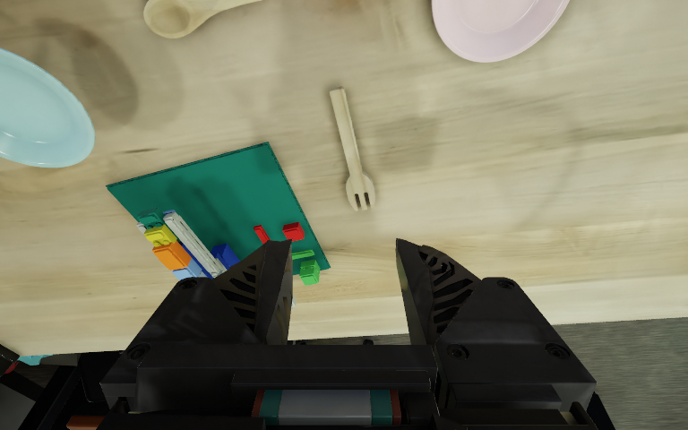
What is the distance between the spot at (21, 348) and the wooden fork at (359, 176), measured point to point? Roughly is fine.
60 centimeters

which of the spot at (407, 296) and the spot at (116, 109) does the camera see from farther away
the spot at (116, 109)

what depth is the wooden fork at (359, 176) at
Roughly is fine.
29 centimeters

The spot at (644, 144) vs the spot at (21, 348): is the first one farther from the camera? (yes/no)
no

